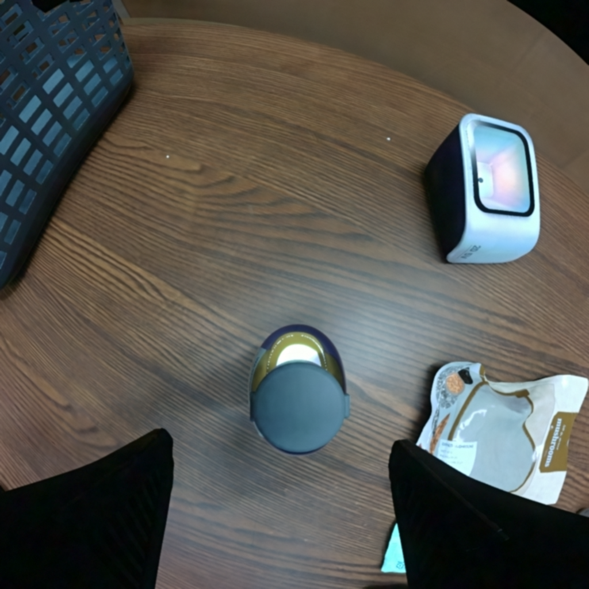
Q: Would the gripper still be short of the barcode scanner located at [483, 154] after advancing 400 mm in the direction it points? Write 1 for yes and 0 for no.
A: 0
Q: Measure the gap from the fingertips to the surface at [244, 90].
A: 373 mm
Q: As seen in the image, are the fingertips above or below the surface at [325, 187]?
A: Below
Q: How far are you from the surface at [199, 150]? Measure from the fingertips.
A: 302 mm
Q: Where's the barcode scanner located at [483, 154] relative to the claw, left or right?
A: Right
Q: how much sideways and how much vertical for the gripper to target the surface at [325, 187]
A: Right by 33 mm; up by 103 mm
